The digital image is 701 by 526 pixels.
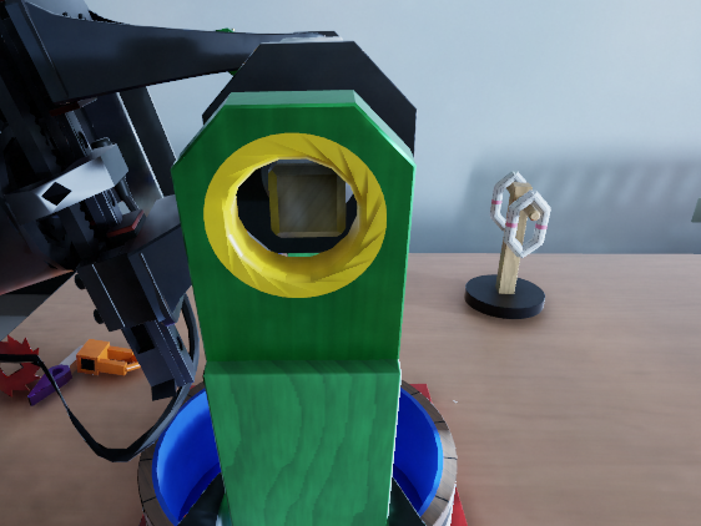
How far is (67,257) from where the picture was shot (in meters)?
0.170

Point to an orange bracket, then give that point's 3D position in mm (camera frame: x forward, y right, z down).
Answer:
(89, 357), at (323, -166, 60)

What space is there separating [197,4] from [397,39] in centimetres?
63.6

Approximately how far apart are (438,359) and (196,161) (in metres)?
0.314

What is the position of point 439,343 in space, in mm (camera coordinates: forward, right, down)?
(372, 62, 57)

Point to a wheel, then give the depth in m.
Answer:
[19,382], 0.304 m

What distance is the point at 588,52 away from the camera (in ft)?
5.708

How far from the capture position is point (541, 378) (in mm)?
336

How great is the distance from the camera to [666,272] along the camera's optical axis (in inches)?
19.17

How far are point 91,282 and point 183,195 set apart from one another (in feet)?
0.382

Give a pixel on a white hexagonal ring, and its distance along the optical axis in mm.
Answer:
(513, 242), 376 mm

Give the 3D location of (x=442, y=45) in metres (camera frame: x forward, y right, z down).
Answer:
(1.726, 0.287, -0.684)

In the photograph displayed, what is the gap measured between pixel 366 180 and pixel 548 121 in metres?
1.931

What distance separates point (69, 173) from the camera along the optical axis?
15.1cm

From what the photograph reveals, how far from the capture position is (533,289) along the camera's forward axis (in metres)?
0.427

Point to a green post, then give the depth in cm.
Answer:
(334, 429), 7.9 cm

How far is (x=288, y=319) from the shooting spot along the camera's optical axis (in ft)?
0.234

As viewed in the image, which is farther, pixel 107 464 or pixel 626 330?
pixel 626 330

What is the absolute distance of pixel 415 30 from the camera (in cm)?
170.9

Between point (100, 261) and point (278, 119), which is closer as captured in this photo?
point (278, 119)

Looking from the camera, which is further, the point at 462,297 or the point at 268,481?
the point at 462,297
